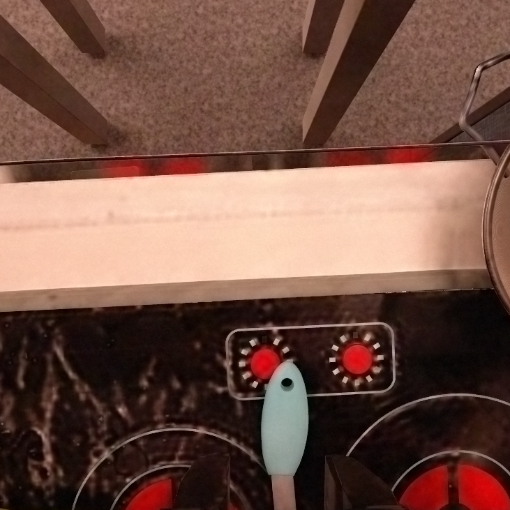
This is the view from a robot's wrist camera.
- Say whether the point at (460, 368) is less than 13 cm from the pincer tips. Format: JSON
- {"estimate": true}
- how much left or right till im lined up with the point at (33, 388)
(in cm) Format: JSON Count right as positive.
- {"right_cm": -10.0}
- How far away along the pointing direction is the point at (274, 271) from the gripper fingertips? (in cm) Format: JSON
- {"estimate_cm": 0.8}
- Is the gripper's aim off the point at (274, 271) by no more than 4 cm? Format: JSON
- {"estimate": false}
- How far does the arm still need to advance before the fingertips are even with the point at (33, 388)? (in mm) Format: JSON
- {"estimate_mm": 5}
